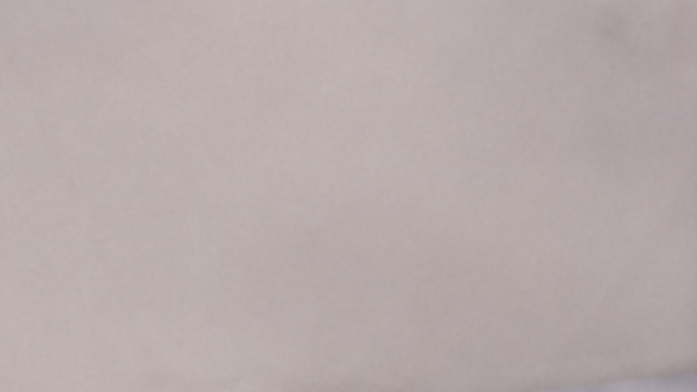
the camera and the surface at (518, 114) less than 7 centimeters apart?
No.
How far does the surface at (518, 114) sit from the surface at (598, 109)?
1.4 centimeters.
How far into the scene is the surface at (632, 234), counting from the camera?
17.4 centimeters.
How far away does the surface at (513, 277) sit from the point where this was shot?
17.6 centimeters.
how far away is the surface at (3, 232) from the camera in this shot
16.4 centimeters.
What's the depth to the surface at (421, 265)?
17.3 centimeters.
